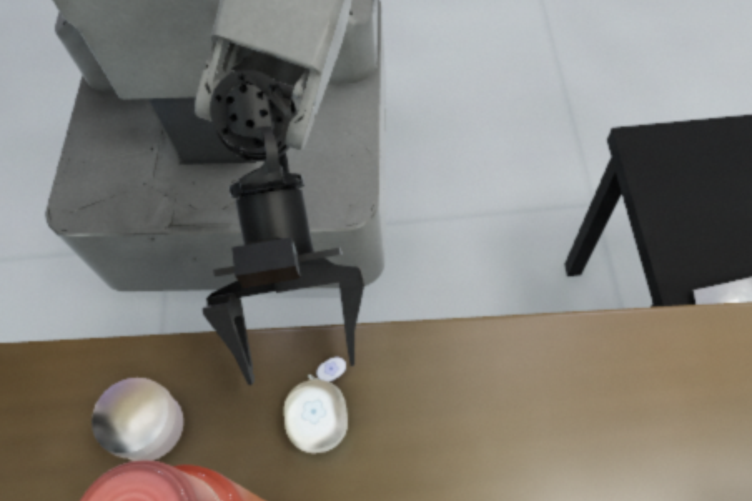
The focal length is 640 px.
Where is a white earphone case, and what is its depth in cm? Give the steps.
Location: (306, 416)
Opposite edges: (284, 405), (345, 405)
Apparent size = 345 - 284 = 61 px
Real size ~ 5.5 cm
Distance = focal length * real size / apparent size = 640 * 5.5 / 61 = 57.7 cm
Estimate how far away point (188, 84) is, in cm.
80.6
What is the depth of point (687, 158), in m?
0.801
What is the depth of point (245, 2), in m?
0.496
